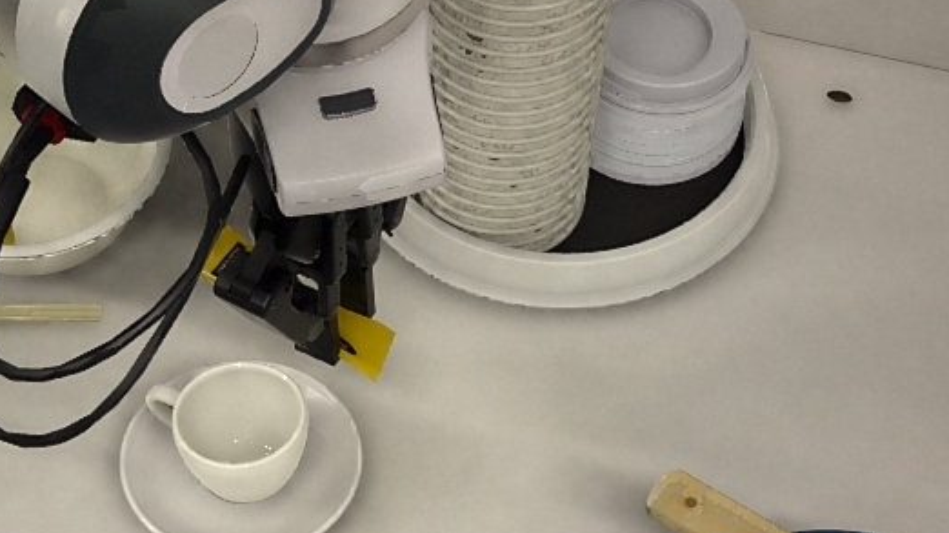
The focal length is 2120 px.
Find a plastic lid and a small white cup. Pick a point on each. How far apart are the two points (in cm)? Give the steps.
Plastic lid: at (664, 50), depth ≈ 108.8 cm
Small white cup: at (224, 433), depth ≈ 104.0 cm
Offset across the image ≈ 30.1 cm
Depth offset = 108.8 - 104.0 = 4.8 cm
Straight-line distance = sqrt(offset across the image^2 + depth offset^2) = sqrt(30.1^2 + 4.8^2) = 30.5 cm
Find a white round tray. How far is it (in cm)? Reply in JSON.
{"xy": [660, 250], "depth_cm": 106.8}
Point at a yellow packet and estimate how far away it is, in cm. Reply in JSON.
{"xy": [371, 353], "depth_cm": 97.7}
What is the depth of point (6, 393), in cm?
109.1
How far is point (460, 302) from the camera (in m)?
1.098
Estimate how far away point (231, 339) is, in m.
1.098
